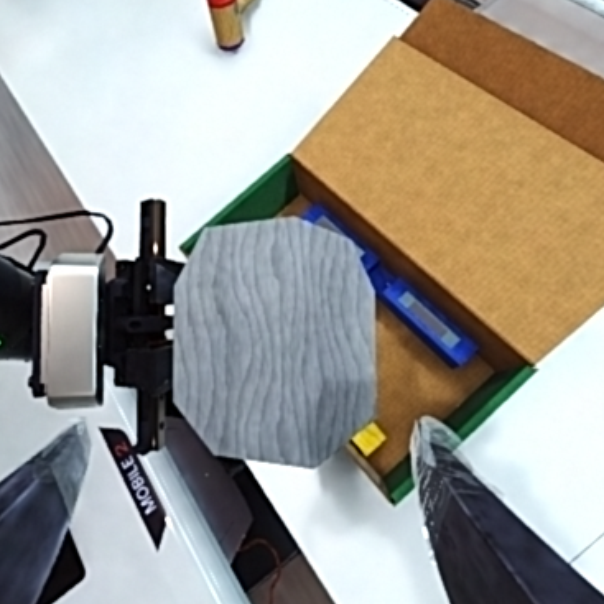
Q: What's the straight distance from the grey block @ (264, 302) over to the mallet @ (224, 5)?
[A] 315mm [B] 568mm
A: B
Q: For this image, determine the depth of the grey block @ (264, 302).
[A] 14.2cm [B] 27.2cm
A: A
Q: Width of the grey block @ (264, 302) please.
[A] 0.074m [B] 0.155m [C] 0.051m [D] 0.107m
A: A
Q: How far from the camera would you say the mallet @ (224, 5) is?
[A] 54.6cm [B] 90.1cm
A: A
